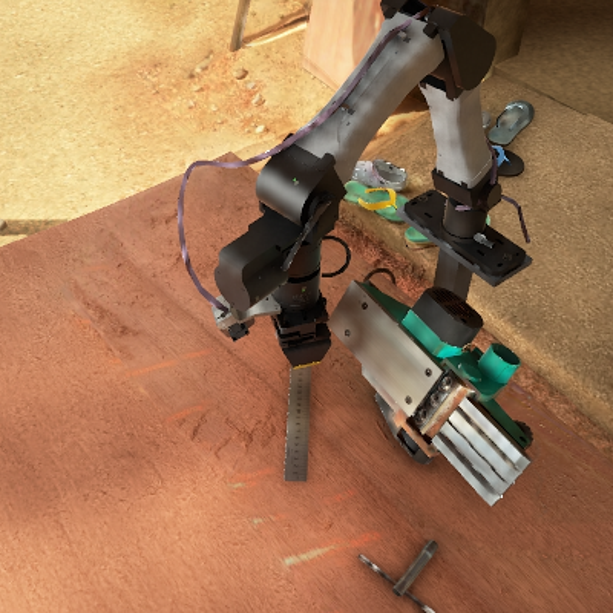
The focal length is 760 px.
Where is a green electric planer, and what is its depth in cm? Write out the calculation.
Location: (400, 348)
Edges: (350, 283), (524, 471)
Span in the image = √((524 - 350)² + (471 - 283)²) = 256 px
Actual span ≈ 30.2 cm
Distance = focal length · actual span / span in the image = 760 · 30.2 / 256 = 89.7 cm
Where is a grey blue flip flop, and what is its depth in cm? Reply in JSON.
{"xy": [509, 131], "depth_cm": 229.4}
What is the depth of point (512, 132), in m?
2.287
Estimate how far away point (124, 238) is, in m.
1.215
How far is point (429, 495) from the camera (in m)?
0.890
